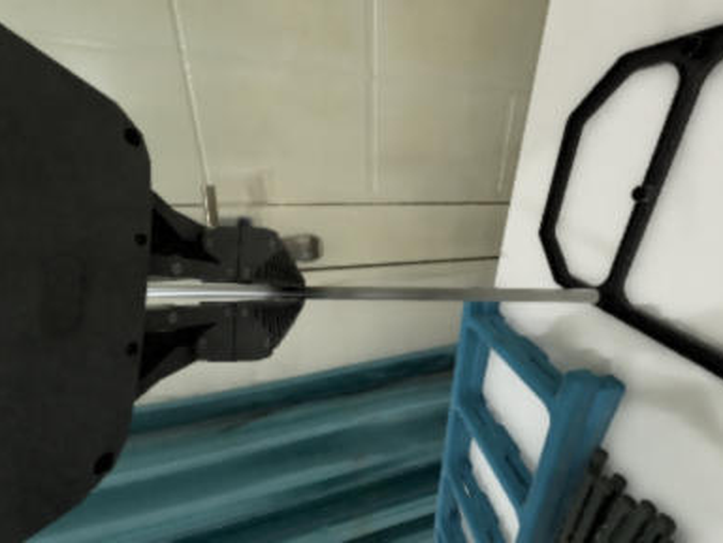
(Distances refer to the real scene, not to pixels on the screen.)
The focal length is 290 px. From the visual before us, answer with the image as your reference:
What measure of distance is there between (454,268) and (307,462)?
0.579m

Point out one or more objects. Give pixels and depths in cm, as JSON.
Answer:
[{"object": "grey metal rod", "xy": [494, 293], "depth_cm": 17.5}, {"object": "dark grey rod", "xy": [641, 523], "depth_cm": 18.4}]

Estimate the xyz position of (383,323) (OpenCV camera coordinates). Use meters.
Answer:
(0.060, 0.116, 0.655)

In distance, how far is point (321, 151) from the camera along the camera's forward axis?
51.0 centimetres

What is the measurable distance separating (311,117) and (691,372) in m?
0.542

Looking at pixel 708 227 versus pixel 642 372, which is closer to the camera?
pixel 708 227

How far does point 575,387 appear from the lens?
7.86 inches

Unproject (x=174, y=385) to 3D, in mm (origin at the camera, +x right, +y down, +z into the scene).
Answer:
(-353, 223, 633)

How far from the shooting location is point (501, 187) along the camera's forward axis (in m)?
0.580

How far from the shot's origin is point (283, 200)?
21.01 inches

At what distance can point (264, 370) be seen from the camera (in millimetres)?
653

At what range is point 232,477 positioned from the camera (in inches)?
27.60

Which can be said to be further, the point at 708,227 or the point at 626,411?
the point at 626,411

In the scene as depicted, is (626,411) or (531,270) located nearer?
(626,411)

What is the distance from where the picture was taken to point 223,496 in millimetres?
681

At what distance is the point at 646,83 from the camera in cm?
17.4

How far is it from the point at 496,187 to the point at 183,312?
2.034ft

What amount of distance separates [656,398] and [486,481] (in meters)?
0.335
